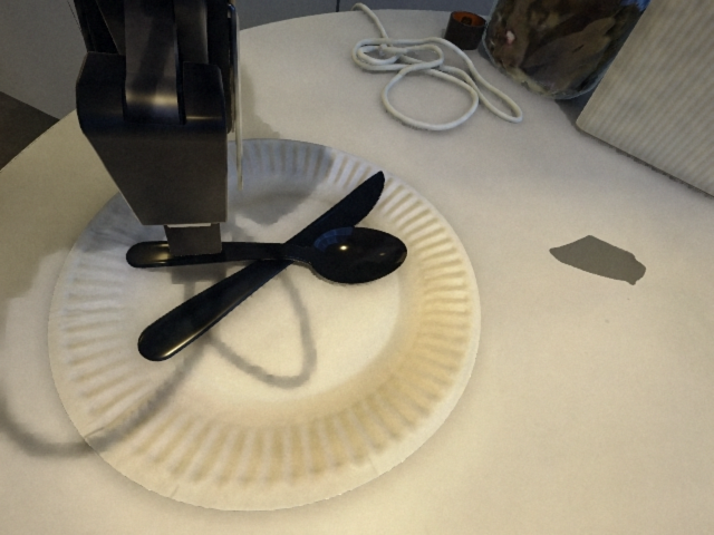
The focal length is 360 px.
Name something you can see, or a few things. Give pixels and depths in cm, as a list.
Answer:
- knife [167,336]: 17.9 cm
- white cable [384,50]: 38.9 cm
- black spoon [346,265]: 22.4 cm
- dark tape roll [470,30]: 42.2 cm

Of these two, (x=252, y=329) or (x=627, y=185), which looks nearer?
(x=252, y=329)

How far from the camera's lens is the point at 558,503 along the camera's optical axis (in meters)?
0.168

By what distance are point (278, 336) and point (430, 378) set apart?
0.268 ft

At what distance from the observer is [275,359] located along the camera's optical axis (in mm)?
187

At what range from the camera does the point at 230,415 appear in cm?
16.5

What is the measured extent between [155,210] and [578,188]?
1.069ft

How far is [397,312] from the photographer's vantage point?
8.37 inches

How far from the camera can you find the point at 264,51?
1.219ft

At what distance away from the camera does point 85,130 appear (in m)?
0.069

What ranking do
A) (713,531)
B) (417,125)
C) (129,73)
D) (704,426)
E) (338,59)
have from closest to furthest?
(129,73)
(713,531)
(704,426)
(417,125)
(338,59)

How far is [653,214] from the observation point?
11.98 inches

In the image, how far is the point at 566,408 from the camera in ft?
0.641

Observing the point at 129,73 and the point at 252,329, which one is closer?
the point at 129,73

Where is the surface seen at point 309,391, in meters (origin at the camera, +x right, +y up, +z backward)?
(-0.024, -0.062, -0.180)

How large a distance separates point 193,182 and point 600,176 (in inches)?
13.95

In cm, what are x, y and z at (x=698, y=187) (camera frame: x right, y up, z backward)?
(31.1, 7.2, -32.9)

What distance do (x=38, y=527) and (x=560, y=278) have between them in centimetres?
29.8
